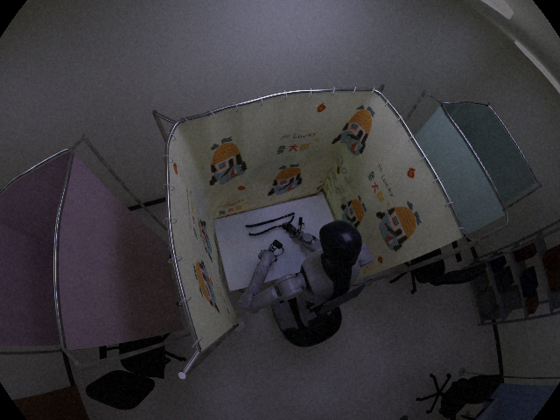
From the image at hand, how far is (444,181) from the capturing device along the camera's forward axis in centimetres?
124.1

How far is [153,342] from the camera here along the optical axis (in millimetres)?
1547

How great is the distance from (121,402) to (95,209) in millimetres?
1315

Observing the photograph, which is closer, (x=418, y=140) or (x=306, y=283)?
(x=306, y=283)

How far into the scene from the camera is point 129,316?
91.7 cm

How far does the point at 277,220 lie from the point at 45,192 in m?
1.727

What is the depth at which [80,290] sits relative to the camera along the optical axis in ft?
2.009

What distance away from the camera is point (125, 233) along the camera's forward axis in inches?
45.60

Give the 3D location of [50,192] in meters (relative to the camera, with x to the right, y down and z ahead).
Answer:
(-1.324, -0.103, 0.821)

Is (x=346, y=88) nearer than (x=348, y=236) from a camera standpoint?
No

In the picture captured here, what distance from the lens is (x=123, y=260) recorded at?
3.479ft

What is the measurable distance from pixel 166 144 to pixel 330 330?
2.051 metres

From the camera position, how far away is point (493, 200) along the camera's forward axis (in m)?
0.893

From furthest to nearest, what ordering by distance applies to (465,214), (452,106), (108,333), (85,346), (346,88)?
(452,106) > (465,214) > (346,88) > (108,333) > (85,346)

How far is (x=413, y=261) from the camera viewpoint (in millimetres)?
2114

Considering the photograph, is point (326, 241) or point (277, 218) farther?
point (277, 218)

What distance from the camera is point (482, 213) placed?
3.226 ft

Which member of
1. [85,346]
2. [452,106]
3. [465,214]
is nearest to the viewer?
[85,346]

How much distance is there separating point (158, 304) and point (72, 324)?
93.8cm

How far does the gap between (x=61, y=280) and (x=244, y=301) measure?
3.126 feet

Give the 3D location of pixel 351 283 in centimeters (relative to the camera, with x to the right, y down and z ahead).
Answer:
(38.9, 40.3, 115.0)

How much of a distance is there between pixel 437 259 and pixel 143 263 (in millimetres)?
1799

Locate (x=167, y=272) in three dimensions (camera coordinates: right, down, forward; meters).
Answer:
(-0.991, 0.551, 1.777)
